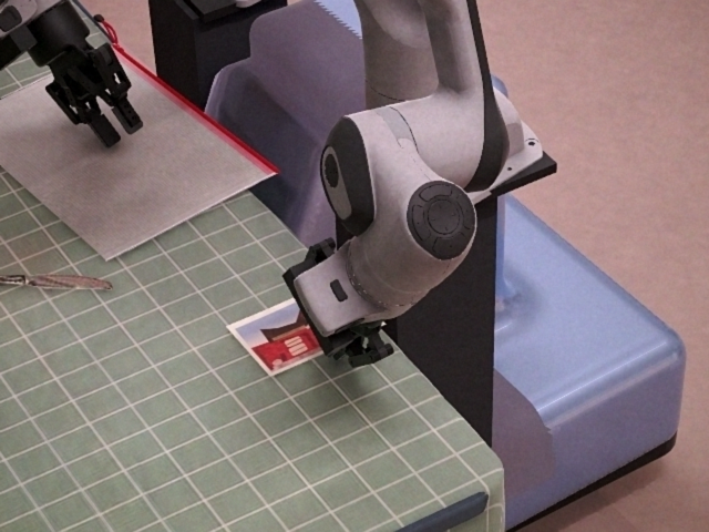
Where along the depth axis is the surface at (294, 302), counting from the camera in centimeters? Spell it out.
two hundred nineteen centimetres
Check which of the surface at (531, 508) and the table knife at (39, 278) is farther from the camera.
the surface at (531, 508)
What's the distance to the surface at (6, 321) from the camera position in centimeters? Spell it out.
two hundred nineteen centimetres
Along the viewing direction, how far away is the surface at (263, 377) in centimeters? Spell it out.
two hundred eleven centimetres
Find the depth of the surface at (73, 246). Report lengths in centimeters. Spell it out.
two hundred twenty-eight centimetres
